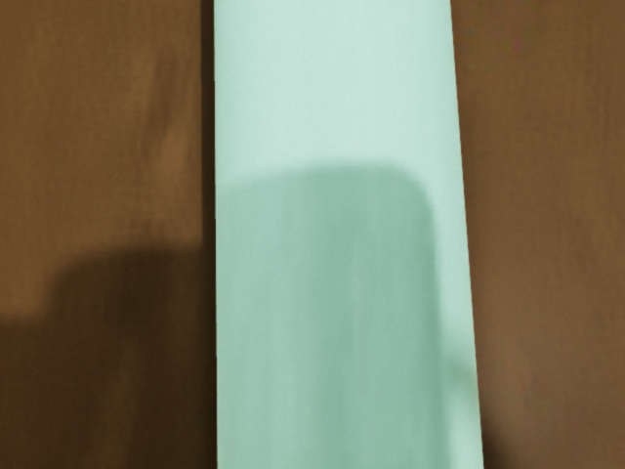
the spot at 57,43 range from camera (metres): 0.120
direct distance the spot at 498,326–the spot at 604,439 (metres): 0.023
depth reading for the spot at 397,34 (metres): 0.078
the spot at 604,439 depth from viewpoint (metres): 0.105
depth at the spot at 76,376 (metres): 0.107
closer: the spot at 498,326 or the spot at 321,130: spot at 321,130
